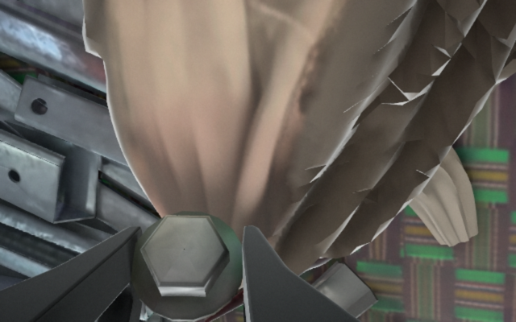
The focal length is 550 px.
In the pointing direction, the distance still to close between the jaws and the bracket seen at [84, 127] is two hundred eight millimetres.
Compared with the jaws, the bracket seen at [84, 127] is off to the left.
